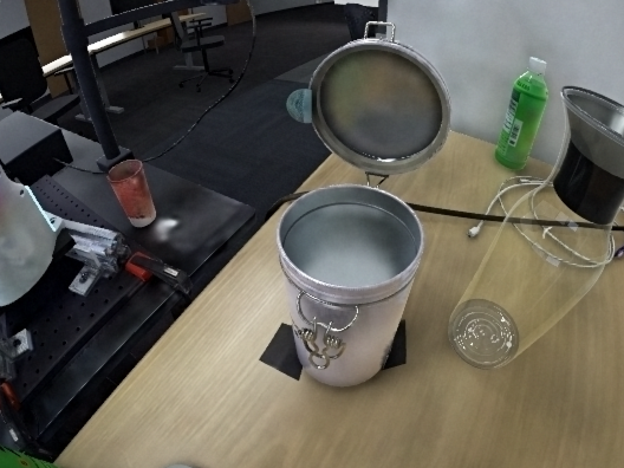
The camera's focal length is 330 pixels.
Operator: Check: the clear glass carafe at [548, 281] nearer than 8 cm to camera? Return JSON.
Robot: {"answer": false}
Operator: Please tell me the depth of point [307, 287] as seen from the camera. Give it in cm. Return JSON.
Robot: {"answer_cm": 17.3}
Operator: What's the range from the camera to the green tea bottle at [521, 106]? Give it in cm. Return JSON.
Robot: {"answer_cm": 43.9}
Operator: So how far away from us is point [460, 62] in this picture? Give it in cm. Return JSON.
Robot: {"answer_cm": 55.1}
